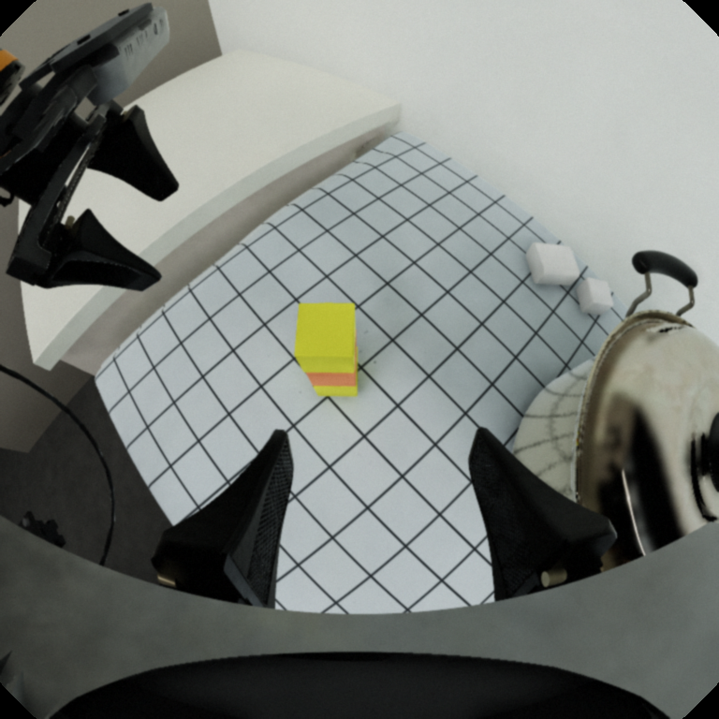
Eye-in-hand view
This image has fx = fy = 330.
Looking through the camera, the orange block @ column 316, row 380 is about 238 millimeters away.
The camera's distance to the white cube @ column 598, row 299 comes out to 287 millimeters.
The silver pot @ column 556, row 455 has a depth from the camera of 184 millimeters.
In this image, the depth of the white block @ column 547, row 268 is roughly 297 millimeters.
